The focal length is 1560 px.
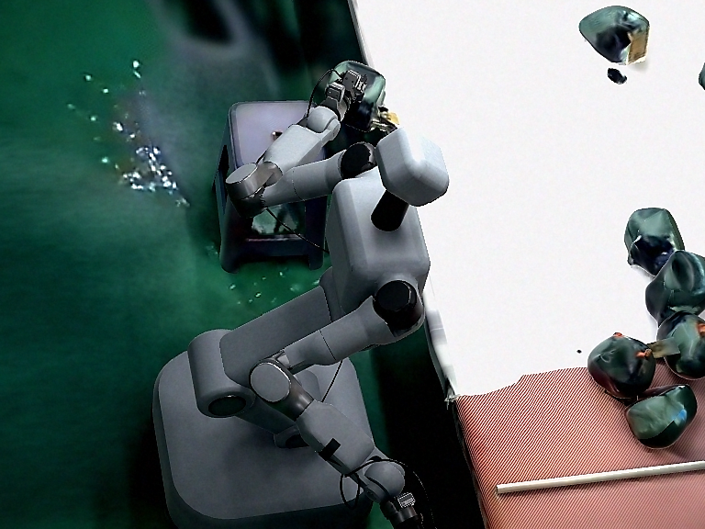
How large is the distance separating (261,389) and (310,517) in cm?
82.7

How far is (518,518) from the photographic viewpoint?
3.856m

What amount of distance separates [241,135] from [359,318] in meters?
1.304

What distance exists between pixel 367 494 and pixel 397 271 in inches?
20.54

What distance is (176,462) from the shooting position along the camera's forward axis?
4.287 m

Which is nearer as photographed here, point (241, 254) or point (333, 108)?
point (333, 108)

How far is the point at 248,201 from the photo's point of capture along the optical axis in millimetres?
3981

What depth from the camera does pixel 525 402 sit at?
159.63 inches

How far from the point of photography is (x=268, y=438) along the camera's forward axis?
435.1 cm

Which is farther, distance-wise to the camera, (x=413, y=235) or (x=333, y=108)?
(x=333, y=108)

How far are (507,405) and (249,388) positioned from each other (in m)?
0.671

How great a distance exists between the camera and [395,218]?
11.944ft

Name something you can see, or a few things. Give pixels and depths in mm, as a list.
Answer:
- dark pouch (622, 27): 4758 mm

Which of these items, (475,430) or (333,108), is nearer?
(475,430)

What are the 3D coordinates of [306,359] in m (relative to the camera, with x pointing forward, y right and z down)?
(3.622, -0.108, 0.221)

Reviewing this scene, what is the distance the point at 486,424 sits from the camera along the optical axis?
13.124 feet

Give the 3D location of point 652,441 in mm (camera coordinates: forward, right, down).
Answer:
(3980, 766, 452)

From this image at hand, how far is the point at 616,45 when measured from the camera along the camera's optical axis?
478.4 cm
